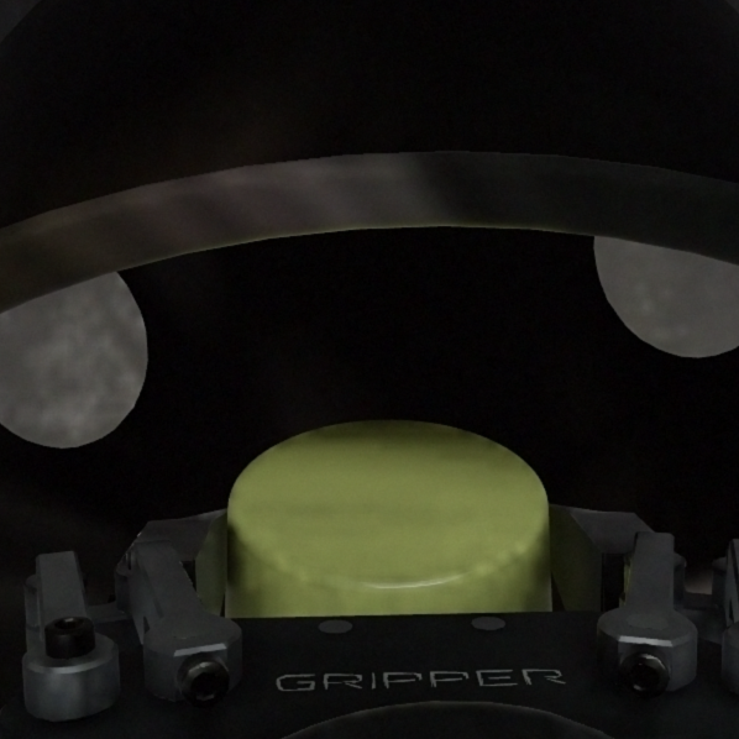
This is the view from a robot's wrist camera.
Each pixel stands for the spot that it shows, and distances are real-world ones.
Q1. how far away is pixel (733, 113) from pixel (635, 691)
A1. Around 7.8 cm.

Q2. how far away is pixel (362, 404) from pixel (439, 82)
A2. Around 17.2 cm.

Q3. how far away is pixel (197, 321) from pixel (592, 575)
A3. Around 13.3 cm.

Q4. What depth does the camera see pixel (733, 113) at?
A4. Around 13.8 cm.

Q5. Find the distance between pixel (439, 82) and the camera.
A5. Around 12.3 cm.

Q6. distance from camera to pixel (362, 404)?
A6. Around 28.9 cm.

